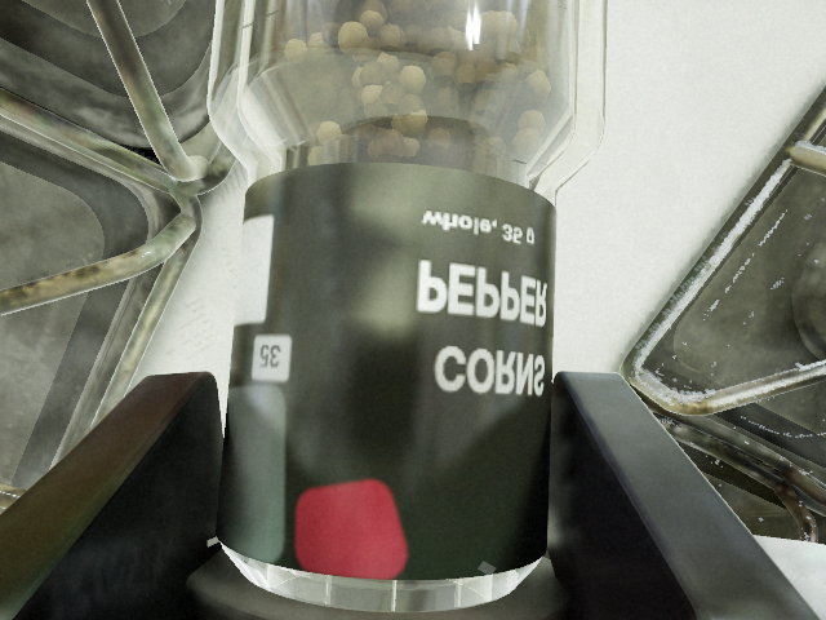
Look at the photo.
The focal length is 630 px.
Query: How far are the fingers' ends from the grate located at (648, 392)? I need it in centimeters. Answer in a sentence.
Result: The separation between the fingertips and the grate located at (648, 392) measures 20.0 centimeters.
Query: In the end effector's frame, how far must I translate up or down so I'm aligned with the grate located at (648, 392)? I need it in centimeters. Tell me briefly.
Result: It's 6.4 centimeters down.
